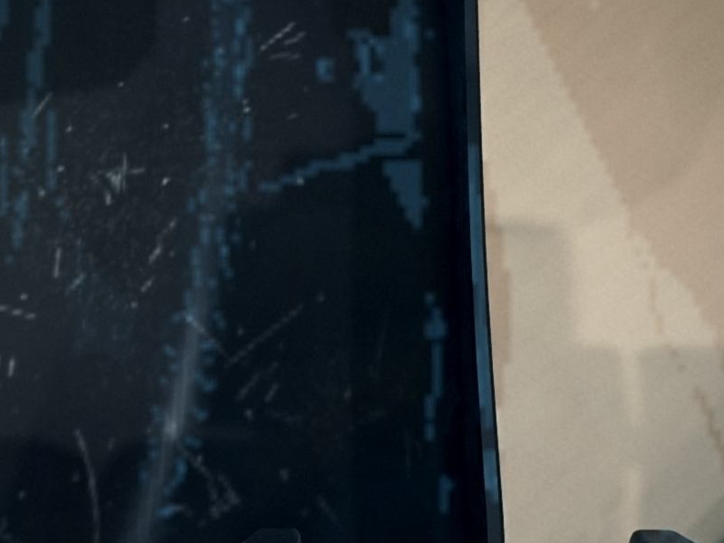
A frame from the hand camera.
Which one's further back, the spot at pixel (136, 262) or the spot at pixel (501, 467)? Answer in a sentence.
Answer:
Given the spot at pixel (136, 262) and the spot at pixel (501, 467), the farther one from the lens is the spot at pixel (501, 467).
Tell me the distance from the viewpoint to the spot at pixel (237, 30). Answer in a sentence.
Answer:
The spot at pixel (237, 30) has a depth from the camera of 17.9 cm.
Give an estimate of the distance between the spot at pixel (16, 488) and the spot at pixel (550, 90). Answer in a sentence.
Answer:
The straight-line distance between the spot at pixel (16, 488) and the spot at pixel (550, 90) is 37.4 cm.
What's the distance between the spot at pixel (136, 262) and the spot at pixel (279, 324)? Answer in a sentence.
Answer:
The Euclidean distance from the spot at pixel (136, 262) to the spot at pixel (279, 324) measures 2.5 cm.
distance camera the spot at pixel (550, 90)
Answer in a sentence.
Answer:
In this image, the depth of the spot at pixel (550, 90) is roughly 48.3 cm.
Say the depth of the spot at pixel (16, 488). Answer in a sentence.
Answer:
Measured from the camera, the spot at pixel (16, 488) is 14.9 cm away.
Say the depth of the spot at pixel (279, 324). Answer in a sentence.
Answer:
Measured from the camera, the spot at pixel (279, 324) is 15.4 cm away.
